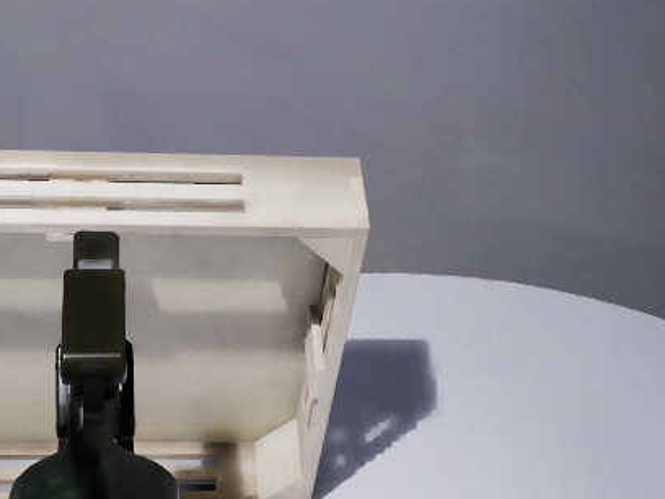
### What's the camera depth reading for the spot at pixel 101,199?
~0.71 m.

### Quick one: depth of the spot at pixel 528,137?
~1.57 m.

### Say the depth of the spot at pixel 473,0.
~1.43 m.

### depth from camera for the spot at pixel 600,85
~1.51 m.

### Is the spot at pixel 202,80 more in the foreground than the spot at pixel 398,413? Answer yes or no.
No.

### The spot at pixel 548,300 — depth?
~1.08 m.

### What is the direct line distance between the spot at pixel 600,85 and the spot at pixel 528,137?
~0.11 m.

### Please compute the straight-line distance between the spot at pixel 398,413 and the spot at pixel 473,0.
~0.59 m.

